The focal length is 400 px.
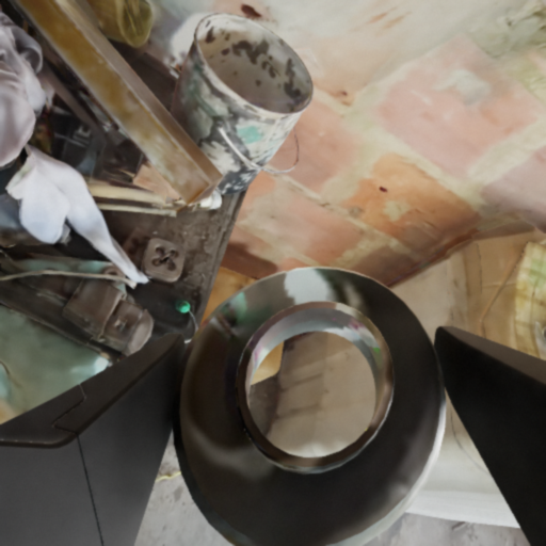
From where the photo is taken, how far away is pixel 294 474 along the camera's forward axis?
0.088 m

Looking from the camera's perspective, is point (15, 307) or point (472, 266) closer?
point (15, 307)

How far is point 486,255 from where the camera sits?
2.389 ft

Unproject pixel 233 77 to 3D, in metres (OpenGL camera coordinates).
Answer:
(-0.059, 0.288, -0.585)

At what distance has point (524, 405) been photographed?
0.076 metres

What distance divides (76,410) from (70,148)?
1.503ft

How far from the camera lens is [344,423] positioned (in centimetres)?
87.9

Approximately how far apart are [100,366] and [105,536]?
365mm

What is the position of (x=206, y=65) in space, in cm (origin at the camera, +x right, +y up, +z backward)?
(-7.3, 22.6, -43.3)

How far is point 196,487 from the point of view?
0.281 ft

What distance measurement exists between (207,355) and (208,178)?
1.128 feet

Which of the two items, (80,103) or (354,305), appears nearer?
(354,305)

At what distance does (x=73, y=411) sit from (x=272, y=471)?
4.5cm

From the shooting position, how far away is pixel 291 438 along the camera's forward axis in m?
1.057

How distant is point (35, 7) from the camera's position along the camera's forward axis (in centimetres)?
39.4

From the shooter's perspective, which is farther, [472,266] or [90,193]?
[472,266]

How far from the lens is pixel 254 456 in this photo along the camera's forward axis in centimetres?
8.9

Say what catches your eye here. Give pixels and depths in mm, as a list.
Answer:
- paint spattered can (230,52): 549 mm
- rounded square block (163,250): 482 mm
- long rectangular bar (170,141): 413 mm
- thick ring (368,500): 86 mm
- white cloth strip (33,212): 397 mm
